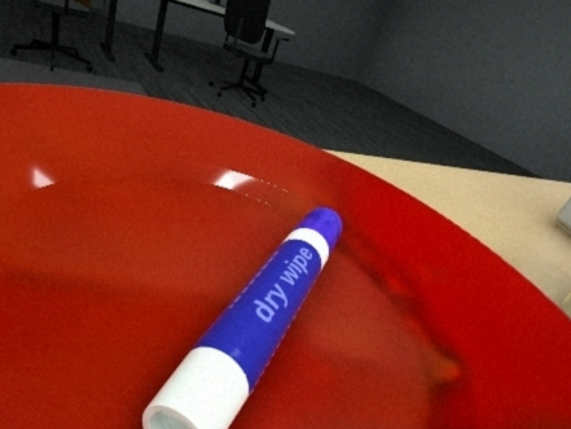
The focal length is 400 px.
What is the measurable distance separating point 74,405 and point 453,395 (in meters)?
0.104

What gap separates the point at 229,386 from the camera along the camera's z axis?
8.1cm

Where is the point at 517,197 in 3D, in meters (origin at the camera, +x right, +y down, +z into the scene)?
(0.205, -0.014, 0.399)

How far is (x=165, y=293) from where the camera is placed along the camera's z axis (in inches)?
4.76

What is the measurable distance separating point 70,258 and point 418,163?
331 millimetres

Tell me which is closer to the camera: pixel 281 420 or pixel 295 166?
pixel 281 420

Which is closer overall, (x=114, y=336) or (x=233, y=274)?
(x=114, y=336)

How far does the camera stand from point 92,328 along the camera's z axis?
10.0cm

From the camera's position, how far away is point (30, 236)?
0.119 m

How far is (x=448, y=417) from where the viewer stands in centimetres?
11.7

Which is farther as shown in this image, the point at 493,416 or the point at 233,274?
the point at 233,274

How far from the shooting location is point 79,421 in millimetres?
79

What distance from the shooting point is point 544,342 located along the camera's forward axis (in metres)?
0.147

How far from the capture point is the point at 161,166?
0.609 feet

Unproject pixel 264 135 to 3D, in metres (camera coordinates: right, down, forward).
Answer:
(-0.013, -0.045, 0.231)

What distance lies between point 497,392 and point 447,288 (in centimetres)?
4.8

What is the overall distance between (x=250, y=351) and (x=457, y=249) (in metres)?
0.129

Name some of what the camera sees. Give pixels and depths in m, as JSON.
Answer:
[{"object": "blue marker", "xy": [229, 345], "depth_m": 0.089}]
